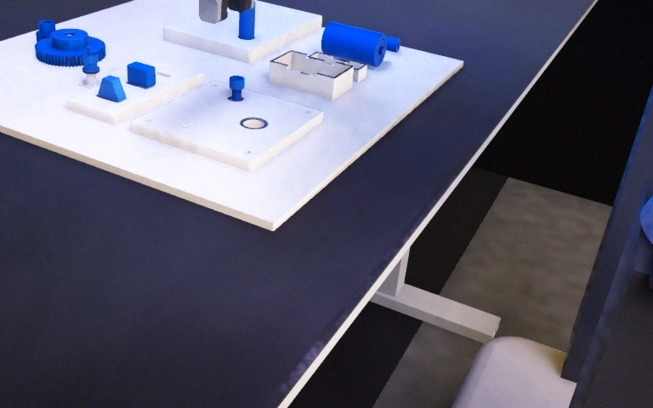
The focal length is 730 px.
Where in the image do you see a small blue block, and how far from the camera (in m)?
[107,83], 0.582 m

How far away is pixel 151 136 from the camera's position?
552 mm

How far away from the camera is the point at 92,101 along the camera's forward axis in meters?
0.582

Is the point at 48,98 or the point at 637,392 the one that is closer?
the point at 637,392

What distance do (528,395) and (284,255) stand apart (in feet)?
2.515

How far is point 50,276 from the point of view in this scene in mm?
411

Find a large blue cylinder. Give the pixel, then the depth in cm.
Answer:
(369, 47), 71.0 cm

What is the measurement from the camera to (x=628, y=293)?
477 millimetres

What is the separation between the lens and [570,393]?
1103 mm

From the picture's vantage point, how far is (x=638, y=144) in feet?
3.044

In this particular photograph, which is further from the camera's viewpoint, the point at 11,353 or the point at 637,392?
the point at 637,392

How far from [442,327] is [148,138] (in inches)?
43.87

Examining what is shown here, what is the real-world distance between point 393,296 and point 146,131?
1.106 meters

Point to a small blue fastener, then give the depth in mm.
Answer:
[238, 82], 597 mm

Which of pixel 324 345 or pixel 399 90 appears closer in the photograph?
pixel 324 345

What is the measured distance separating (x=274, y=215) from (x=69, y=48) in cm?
31.6

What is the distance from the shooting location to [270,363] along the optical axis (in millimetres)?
366

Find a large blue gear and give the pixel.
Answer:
(52, 54)

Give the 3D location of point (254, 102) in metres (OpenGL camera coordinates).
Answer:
(-0.059, 0.084, -0.607)

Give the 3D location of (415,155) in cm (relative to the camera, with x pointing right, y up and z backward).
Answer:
(7.0, 3.8, -57.9)

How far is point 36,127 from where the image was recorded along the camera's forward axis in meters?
0.555
